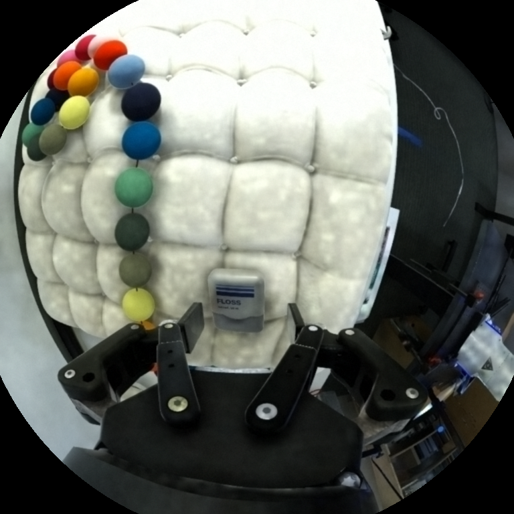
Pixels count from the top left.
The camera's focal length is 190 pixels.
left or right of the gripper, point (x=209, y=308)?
Left, I think.
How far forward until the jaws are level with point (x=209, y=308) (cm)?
1.5 centimeters from the fingertips.
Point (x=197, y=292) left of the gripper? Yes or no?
Yes.
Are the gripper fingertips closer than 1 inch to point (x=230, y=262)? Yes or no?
No.
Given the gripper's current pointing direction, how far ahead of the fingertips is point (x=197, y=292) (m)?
Roughly 0.006 meters ahead of the tips.
